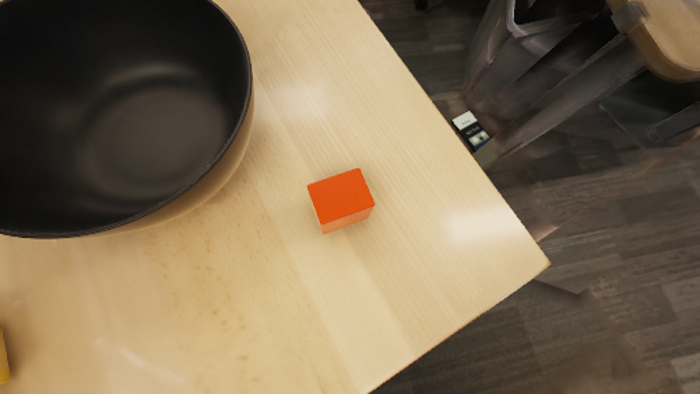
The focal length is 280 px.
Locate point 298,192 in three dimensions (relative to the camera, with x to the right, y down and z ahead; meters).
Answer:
(-0.039, -0.004, 0.210)

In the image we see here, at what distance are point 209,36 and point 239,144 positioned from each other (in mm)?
99

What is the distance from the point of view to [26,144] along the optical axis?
0.181 m

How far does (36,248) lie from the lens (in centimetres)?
18.7

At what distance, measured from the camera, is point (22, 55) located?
180mm

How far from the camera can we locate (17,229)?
132mm

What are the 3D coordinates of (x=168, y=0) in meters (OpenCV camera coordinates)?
(-0.123, -0.133, 0.188)

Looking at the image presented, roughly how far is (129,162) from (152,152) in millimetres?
17

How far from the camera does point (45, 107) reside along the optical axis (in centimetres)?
19.3

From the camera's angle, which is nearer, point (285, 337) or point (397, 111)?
point (285, 337)

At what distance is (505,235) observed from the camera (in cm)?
21.0

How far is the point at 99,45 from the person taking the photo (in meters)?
0.202

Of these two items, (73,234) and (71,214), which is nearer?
(73,234)

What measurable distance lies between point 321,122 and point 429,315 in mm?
167

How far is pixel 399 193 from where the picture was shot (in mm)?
215

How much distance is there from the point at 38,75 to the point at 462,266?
32.1 centimetres
